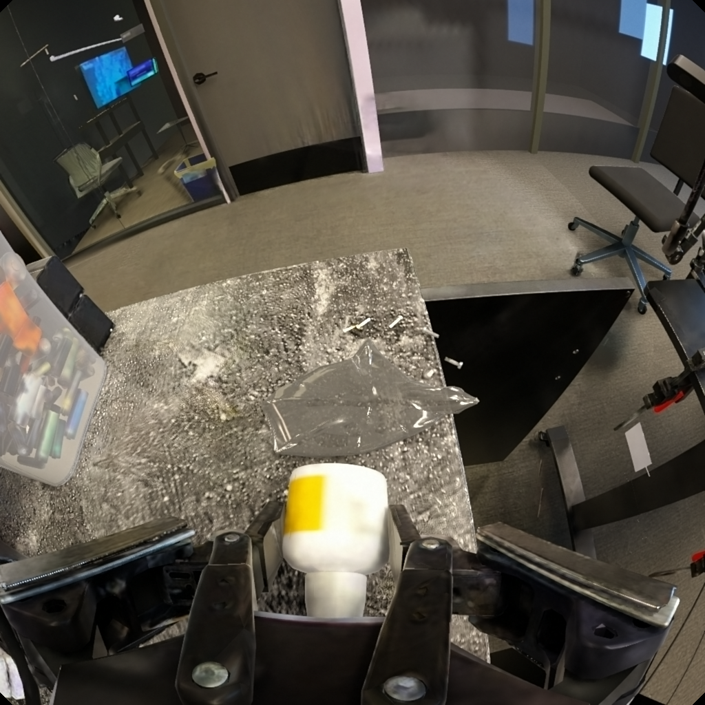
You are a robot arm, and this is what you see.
The surface at x=495, y=615 or the swivel chair near x=679, y=160, which one's closer?
the surface at x=495, y=615

Please verify whether the lens is less than 240mm from the white bottle near x=353, y=515.
yes

The surface at x=498, y=596 — depth?
69mm

What's the additional depth of the surface at x=677, y=387 compared with the surface at x=369, y=480?
189mm

Distance, the white bottle near x=353, y=515 to the swivel chair near x=679, y=160?
1966mm

which is deeper the surface at x=395, y=701 or the surface at x=291, y=538
the surface at x=291, y=538

Less than 3800mm from the camera: is that where the surface at x=184, y=284 is?
yes

Could you work out the distance between the surface at x=184, y=284 and the surface at x=395, y=701?
1985mm

